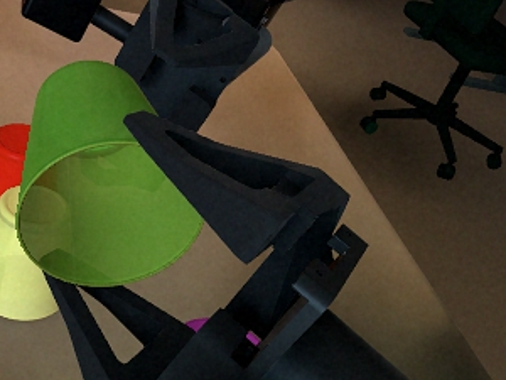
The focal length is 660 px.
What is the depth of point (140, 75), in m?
0.42
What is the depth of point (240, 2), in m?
0.48
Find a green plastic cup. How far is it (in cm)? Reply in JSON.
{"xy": [76, 156], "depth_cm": 33.9}
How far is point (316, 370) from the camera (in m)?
0.23
